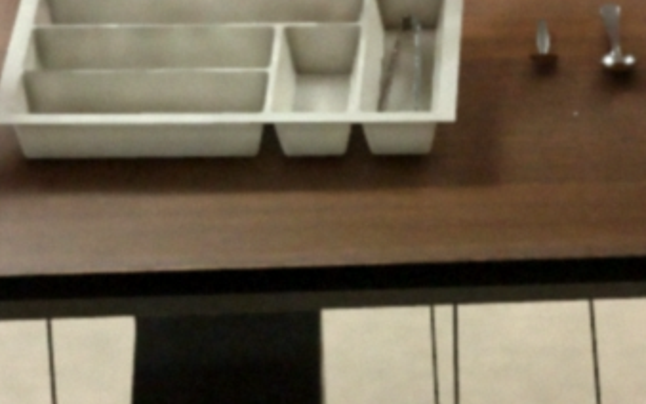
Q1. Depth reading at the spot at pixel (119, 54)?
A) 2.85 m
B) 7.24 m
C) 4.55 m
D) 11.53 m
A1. C) 4.55 m

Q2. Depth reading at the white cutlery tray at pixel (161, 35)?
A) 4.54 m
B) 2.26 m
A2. A) 4.54 m

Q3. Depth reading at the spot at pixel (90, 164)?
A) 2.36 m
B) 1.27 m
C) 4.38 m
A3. C) 4.38 m

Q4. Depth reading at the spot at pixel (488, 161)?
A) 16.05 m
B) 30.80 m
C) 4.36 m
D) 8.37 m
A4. C) 4.36 m

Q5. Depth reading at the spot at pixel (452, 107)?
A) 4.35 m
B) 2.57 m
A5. A) 4.35 m

